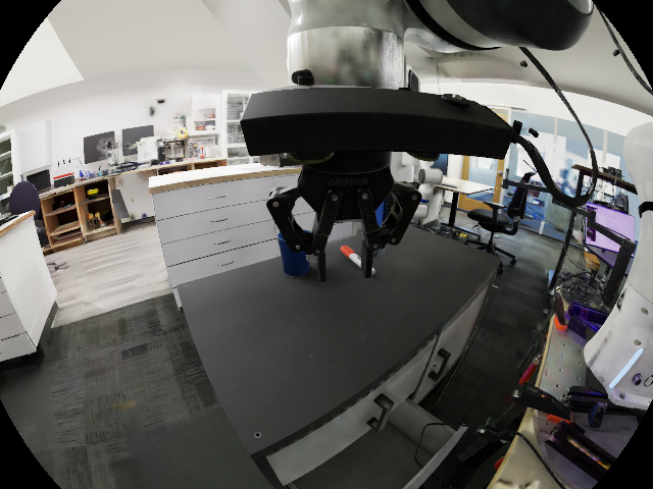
Of the two, the cabinet door at (455, 326) and the cabinet drawer at (309, 458), the farther is the cabinet door.
The camera depth at the surface at (349, 143) is 9.9 centimeters.
How much farther the surface at (473, 272) is than the surface at (204, 323) from the camera: 17.6 centimeters.
Out of the surface at (433, 46) and the surface at (421, 98), the one further from the camera is the surface at (433, 46).
The distance from the camera to the surface at (235, 276) is 50.1 centimeters.
Judging by eye, the surface at (311, 52) is 12.2 centimeters from the camera.
Going straight from the cabinet door at (455, 326) to the surface at (349, 143) covers 50.2 centimeters.
